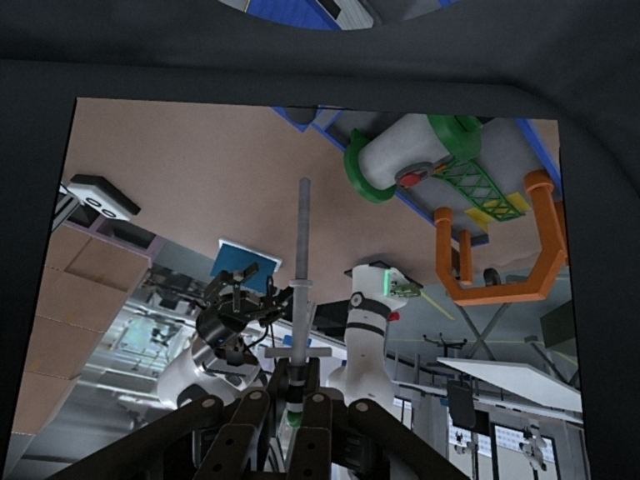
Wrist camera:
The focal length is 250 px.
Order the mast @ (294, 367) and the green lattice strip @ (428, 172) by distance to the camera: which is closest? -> mast
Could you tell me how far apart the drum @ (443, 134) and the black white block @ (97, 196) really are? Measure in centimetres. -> 101.7
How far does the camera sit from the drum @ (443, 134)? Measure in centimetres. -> 14.0
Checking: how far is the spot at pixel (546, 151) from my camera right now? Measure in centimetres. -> 19.3
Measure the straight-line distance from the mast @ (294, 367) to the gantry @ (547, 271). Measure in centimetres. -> 18.3
